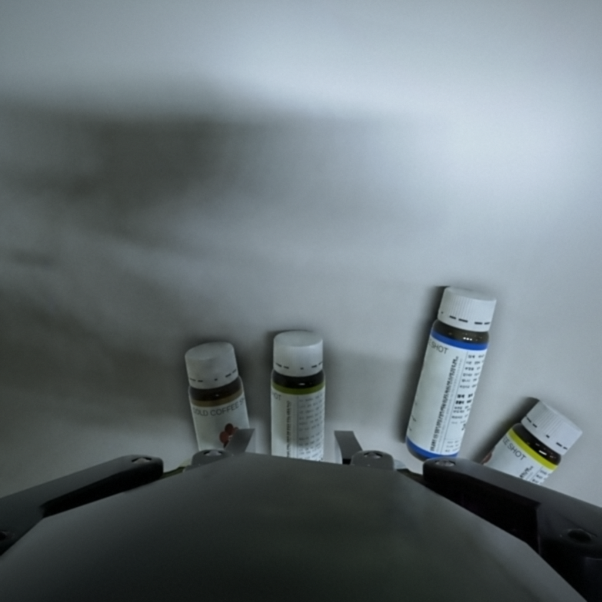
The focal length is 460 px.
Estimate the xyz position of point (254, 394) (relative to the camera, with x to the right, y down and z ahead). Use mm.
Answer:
(-22, 45, 222)

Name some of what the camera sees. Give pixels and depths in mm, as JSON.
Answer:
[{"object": "white vial", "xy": [444, 355], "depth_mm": 194}]

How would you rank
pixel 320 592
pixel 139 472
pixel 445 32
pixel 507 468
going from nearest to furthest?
1. pixel 320 592
2. pixel 139 472
3. pixel 445 32
4. pixel 507 468

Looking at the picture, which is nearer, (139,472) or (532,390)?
(139,472)

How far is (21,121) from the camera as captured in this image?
0.190 m

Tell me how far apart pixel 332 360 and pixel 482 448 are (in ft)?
0.292

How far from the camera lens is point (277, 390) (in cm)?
19.9

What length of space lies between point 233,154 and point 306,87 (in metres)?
0.040

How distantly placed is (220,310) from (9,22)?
14.1 cm

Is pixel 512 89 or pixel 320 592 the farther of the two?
pixel 512 89

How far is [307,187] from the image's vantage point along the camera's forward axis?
7.75 inches

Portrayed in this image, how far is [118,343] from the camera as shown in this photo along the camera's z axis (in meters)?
0.215

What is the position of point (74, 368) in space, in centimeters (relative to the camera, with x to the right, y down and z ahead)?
(-10.7, 3.2, 21.9)

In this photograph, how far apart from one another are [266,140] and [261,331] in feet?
0.275

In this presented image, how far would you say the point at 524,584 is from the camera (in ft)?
0.108

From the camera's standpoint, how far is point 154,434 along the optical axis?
0.228m

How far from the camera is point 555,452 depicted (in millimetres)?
206

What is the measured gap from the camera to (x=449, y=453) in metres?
0.204
